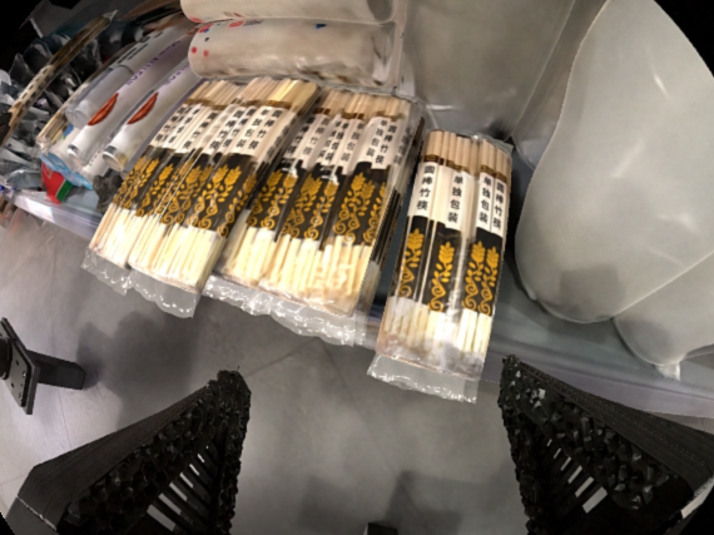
Does reaching the chopstick pack located at (x=192, y=221) mean moving the hand left or right?
1: right
2: left
Answer: 2
Compare pixel (x=480, y=479) and pixel (x=282, y=186): which is nearer the fingertips?
1: pixel (x=480, y=479)
2: pixel (x=282, y=186)
Answer: 2
How far does the arm still need to advance before the fingertips are even with the chopstick pack located at (x=192, y=221)?
1: 0.12 m
2: 0.26 m
3: 0.17 m
Answer: 1
